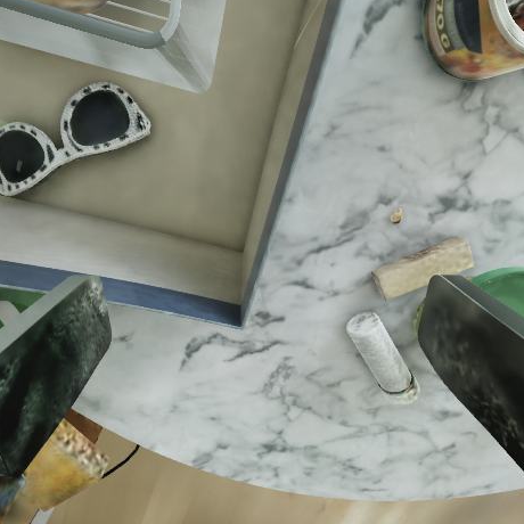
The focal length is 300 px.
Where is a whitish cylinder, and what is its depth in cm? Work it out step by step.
Location: (401, 384)
Edge pixels: (357, 314), (404, 394)
Apparent size = sqrt((404 - 357)**2 + (394 - 314)**2) = 93 px
Real size ~ 8.0 cm
Distance from the camera = focal length * real size / apparent size = 300 * 8.0 / 93 = 25.8 cm
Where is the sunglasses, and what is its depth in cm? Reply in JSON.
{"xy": [131, 121], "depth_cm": 20.7}
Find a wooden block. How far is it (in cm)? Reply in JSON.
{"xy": [456, 252], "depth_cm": 24.0}
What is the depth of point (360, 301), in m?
0.271
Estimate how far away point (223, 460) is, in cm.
33.3
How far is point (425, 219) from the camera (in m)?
0.247
